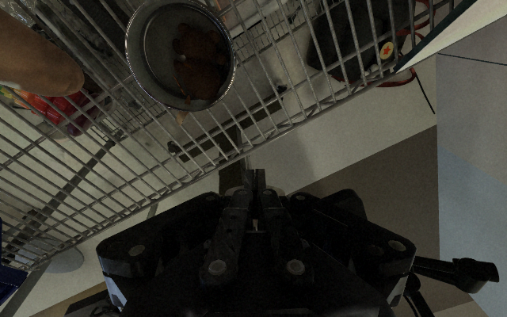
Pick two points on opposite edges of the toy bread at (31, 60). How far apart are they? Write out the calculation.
Physical span: about 4.7 cm
Opposite edges: (14, 87), (46, 39)
Span in the image = sqrt((46 - 14)^2 + (87 - 39)^2) = 58 px
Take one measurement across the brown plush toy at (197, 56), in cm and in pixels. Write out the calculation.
Physical span: about 5.7 cm
Opposite edges: (190, 93), (203, 31)
Span in the image = sqrt((203 - 190)^2 + (93 - 31)^2) = 63 px
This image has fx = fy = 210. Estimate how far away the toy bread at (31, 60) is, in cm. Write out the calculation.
Depth = focal length * physical span / span in the image = 210 * 4.7 / 58 = 17.0 cm
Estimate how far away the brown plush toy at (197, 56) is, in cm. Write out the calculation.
Depth = focal length * physical span / span in the image = 210 * 5.7 / 63 = 19.0 cm
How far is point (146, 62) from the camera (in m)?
0.214
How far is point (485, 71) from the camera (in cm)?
78.7
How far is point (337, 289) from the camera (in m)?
0.067
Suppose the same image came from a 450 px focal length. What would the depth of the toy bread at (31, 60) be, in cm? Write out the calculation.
Depth = focal length * physical span / span in the image = 450 * 4.7 / 58 = 36.5 cm
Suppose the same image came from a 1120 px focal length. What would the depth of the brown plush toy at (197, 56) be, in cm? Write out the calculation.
Depth = focal length * physical span / span in the image = 1120 * 5.7 / 63 = 101.3 cm
